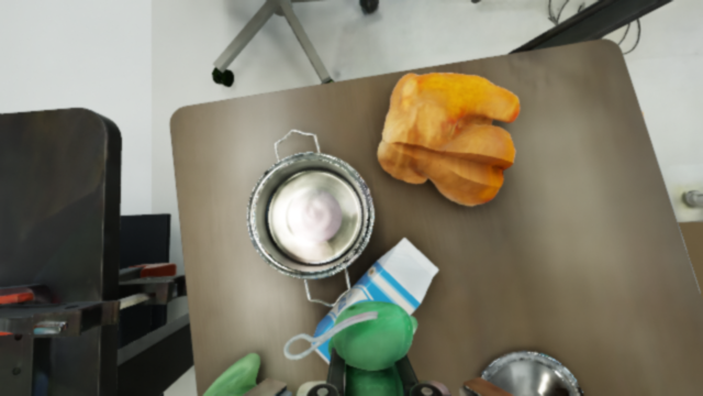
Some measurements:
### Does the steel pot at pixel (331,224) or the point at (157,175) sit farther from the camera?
the point at (157,175)

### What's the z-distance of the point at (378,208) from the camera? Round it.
9 in

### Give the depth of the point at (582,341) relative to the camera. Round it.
9 in

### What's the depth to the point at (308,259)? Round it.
9 in

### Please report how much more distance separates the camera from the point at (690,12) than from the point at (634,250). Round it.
32 in

